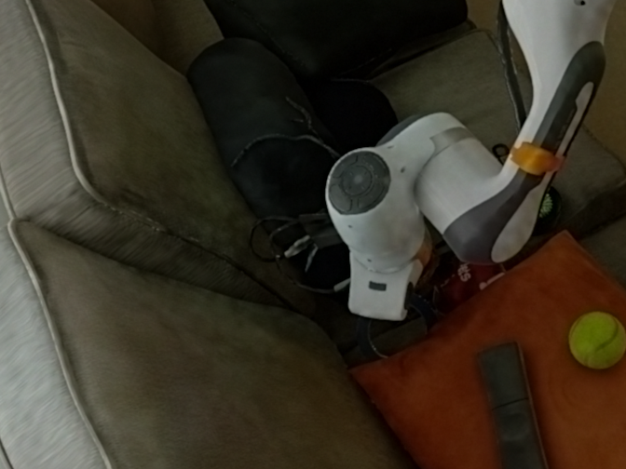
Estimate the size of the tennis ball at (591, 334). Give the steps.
Actual span: about 6.3 cm
Endpoints: (577, 320), (618, 360)
Apparent span = sqrt((618 - 577)^2 + (360 - 320)^2) = 57 px
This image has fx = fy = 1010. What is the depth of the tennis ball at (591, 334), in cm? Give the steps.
Distance = focal length * actual span / apparent span = 1010 * 6.3 / 57 = 111.6 cm
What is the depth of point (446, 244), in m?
1.24
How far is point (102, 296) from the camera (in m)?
0.99
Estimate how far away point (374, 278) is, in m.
1.12
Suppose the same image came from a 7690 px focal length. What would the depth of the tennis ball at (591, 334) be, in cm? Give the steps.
Distance = focal length * actual span / apparent span = 7690 * 6.3 / 57 = 849.9 cm
